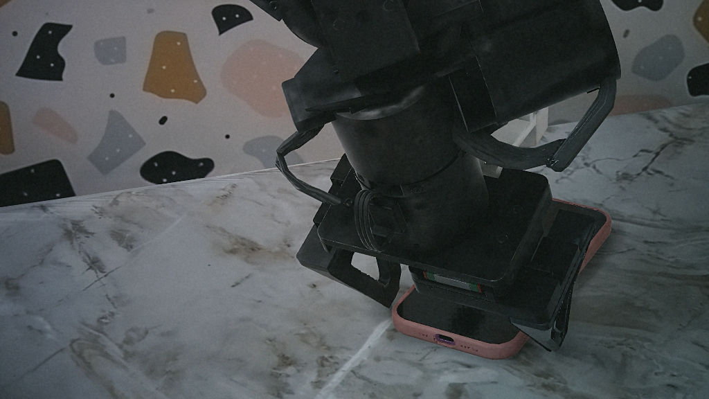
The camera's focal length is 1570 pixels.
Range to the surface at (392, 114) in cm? 67.1 cm
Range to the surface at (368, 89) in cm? 66.9 cm
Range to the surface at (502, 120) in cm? 69.6 cm
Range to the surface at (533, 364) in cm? 81.7 cm
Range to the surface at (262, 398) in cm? 80.5 cm
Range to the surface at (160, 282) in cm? 90.5 cm
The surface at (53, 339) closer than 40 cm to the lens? no
